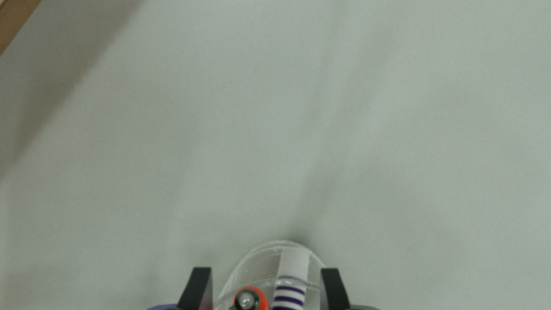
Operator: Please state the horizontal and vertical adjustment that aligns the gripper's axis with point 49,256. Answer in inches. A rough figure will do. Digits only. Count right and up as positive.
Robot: [-5, -1]
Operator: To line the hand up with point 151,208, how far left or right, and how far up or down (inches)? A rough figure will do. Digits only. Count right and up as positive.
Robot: [-3, +0]
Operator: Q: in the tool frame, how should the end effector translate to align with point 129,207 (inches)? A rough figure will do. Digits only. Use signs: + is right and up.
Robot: [-3, +0]
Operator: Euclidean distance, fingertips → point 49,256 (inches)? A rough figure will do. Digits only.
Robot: 7
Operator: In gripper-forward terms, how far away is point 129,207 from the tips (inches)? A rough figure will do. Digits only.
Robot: 4
